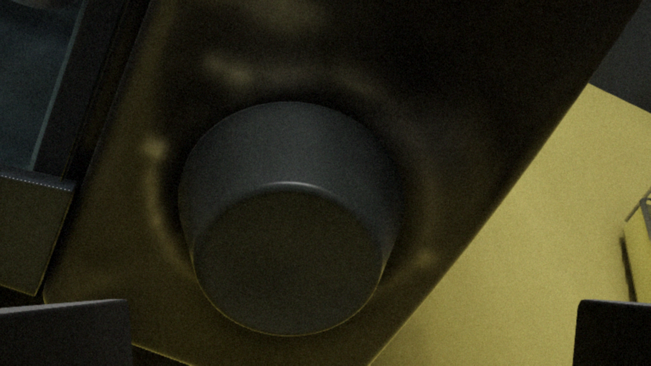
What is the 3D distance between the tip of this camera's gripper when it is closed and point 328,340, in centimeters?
2.4

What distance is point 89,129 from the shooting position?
131 mm

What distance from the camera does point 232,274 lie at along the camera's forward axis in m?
0.113

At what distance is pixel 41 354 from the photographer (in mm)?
83

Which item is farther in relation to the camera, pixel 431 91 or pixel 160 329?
pixel 160 329

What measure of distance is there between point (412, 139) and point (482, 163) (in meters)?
0.012

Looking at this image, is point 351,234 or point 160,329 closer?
point 351,234

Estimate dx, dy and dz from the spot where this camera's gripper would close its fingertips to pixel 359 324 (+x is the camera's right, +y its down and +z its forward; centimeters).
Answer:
(0.2, 0.1, 2.1)

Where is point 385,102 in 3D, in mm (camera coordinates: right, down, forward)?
(9, -12, 118)

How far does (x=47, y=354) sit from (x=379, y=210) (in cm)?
5.0

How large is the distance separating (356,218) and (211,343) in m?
0.049

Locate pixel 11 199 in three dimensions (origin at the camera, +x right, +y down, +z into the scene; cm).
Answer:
(-5.3, 0.3, 13.0)

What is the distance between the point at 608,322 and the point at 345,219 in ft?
0.125

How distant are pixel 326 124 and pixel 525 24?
0.105ft

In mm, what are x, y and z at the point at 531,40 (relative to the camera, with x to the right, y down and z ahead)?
(30, -21, 112)

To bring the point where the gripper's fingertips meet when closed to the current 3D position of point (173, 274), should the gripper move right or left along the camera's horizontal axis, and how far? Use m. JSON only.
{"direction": "left", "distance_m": 0.031}

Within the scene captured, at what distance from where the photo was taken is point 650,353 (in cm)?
9.1

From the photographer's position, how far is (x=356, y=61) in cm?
11.5

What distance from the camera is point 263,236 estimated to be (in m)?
0.110

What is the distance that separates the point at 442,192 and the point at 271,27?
0.126 ft

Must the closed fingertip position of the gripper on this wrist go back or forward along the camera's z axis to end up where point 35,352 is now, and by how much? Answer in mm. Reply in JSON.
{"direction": "back", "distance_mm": 37}

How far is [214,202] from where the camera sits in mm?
109

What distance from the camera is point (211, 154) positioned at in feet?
0.380

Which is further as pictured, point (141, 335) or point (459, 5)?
point (141, 335)

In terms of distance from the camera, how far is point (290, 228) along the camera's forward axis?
0.110m
